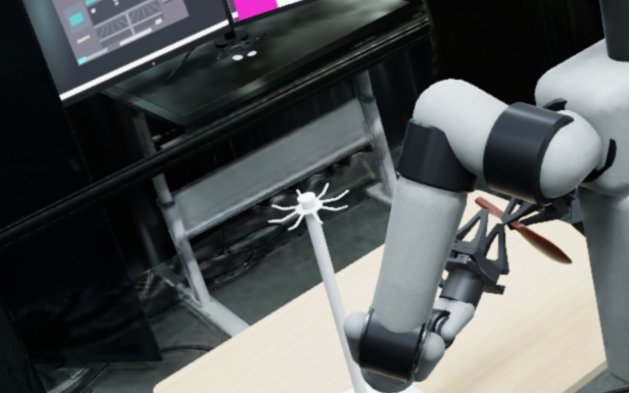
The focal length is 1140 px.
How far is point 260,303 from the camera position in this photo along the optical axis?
337.5 centimetres

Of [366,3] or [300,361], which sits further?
[366,3]

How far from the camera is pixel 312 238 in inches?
63.79

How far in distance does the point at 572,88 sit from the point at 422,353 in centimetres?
34.0

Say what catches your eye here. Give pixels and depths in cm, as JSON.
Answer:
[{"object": "brown wooden spoon", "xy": [539, 243], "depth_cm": 157.1}, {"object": "white hook stand", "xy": [306, 200], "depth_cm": 158.7}]

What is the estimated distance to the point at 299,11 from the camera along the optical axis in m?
3.286

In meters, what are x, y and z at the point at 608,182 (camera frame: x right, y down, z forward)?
(0.307, -0.015, 1.196)

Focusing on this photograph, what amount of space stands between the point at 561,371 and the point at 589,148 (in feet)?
2.401

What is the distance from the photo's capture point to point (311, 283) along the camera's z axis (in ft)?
11.159

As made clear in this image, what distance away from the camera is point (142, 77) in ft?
10.319

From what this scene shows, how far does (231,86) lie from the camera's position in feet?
9.557

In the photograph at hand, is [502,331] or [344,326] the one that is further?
[502,331]

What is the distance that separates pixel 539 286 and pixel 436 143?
88.6 cm

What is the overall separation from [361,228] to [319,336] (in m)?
1.571

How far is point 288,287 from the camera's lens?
134.45 inches

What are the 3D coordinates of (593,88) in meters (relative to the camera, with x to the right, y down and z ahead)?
(0.284, -0.110, 1.163)

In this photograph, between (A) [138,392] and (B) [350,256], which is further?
(B) [350,256]

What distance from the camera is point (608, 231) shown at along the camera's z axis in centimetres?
125.1
